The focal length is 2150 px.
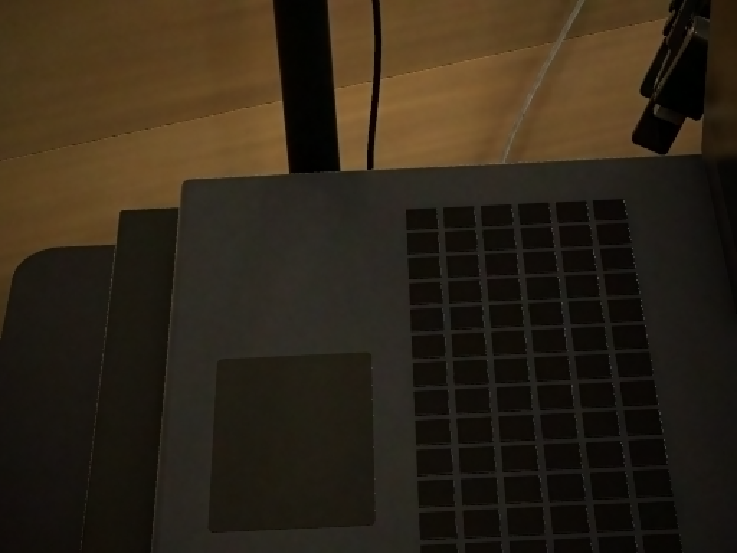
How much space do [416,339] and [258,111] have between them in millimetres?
709

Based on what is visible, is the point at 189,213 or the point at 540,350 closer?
the point at 540,350

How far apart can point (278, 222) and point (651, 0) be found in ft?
2.414

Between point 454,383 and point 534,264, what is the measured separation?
3.62 inches

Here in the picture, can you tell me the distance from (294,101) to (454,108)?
0.642 metres

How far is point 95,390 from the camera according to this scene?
1.200 m

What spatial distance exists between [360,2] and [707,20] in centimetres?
57.3

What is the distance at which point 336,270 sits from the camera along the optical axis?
1.063 meters

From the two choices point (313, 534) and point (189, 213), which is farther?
point (189, 213)

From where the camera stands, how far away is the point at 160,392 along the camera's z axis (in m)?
1.053

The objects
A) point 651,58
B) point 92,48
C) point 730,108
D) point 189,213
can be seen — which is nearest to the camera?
point 730,108

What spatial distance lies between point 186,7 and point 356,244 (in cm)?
59.1

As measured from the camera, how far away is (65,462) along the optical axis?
45.63 inches

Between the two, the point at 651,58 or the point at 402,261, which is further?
the point at 651,58

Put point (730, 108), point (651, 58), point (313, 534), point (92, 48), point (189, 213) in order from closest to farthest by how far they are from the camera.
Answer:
point (313, 534)
point (730, 108)
point (189, 213)
point (92, 48)
point (651, 58)

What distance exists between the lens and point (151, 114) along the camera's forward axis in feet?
5.499

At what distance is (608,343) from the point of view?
1013 millimetres

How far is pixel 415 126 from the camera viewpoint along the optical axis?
5.771 feet

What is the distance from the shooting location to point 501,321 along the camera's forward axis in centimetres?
102.8

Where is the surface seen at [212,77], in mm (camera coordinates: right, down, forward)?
(-121, -155, 1670)

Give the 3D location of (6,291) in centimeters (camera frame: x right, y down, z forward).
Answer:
(-29.3, 1.2, 174.5)

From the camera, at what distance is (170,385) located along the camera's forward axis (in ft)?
3.305

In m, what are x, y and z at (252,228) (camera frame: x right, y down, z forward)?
(-0.059, -0.024, 1.091)
